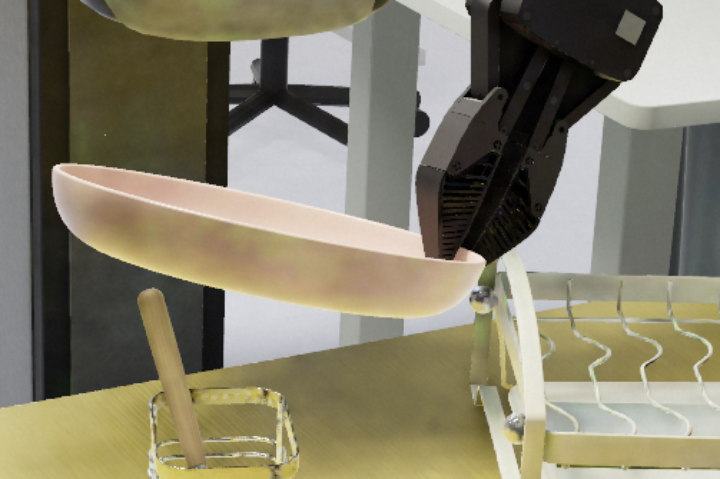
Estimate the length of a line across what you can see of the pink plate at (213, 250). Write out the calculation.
Physical span ≈ 19.4 cm
Edge pixels: (54, 200), (469, 292)
Span in pixels = √((469 − 54)² + (292 − 200)²) = 425 px
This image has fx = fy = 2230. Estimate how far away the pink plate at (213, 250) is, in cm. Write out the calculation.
Distance = focal length × physical span / span in pixels = 2230 × 19.4 / 425 = 101.8 cm
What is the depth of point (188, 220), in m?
0.966
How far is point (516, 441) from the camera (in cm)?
129.8
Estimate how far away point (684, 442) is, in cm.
129.1
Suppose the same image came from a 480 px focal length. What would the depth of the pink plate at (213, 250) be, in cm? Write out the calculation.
Distance = focal length × physical span / span in pixels = 480 × 19.4 / 425 = 21.9 cm
